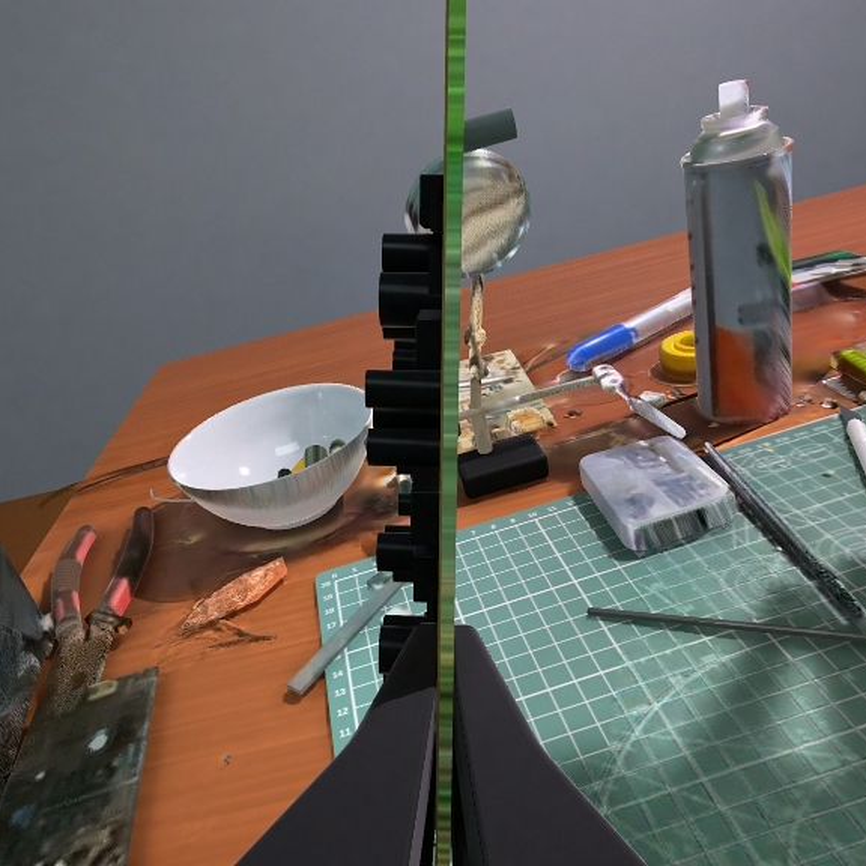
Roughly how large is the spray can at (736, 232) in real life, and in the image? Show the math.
Physical size ≈ 16.2 cm
Edges: (735, 423), (737, 79)
Size in pixels = √((737 - 735)² + (423 - 79)²) = 344 px
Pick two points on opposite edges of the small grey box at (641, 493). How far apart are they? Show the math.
Physical size ≈ 5.2 cm
Edges: (598, 509), (712, 470)
Size in pixels = √((712 - 598)² + (509 - 470)²) = 120 px
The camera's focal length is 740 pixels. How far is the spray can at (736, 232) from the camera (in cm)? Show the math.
Depth = focal length · physical size / size in pixels = 740 · 16.2 / 344 = 34.8 cm
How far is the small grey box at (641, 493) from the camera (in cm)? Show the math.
Depth = focal length · physical size / size in pixels = 740 · 5.2 / 120 = 32.1 cm
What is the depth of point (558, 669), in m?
0.266
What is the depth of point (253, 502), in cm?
35.6
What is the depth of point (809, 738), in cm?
22.1
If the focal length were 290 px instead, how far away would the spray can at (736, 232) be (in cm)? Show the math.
Depth = focal length · physical size / size in pixels = 290 · 16.2 / 344 = 13.7 cm
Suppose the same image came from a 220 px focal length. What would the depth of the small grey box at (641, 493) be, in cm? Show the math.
Depth = focal length · physical size / size in pixels = 220 · 5.2 / 120 = 9.5 cm
